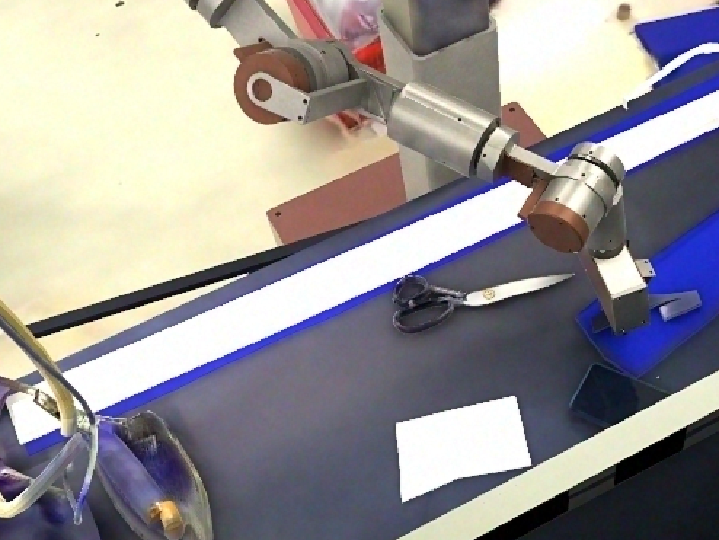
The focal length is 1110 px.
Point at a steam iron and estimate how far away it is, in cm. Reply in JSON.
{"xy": [141, 497], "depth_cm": 124.7}
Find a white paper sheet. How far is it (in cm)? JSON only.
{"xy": [472, 446], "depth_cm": 137.0}
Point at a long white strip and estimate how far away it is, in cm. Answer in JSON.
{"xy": [296, 296], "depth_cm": 152.1}
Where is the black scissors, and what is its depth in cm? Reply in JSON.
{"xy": [498, 290], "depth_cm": 149.2}
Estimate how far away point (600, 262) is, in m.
1.29
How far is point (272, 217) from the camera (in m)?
2.20
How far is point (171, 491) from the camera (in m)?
1.31
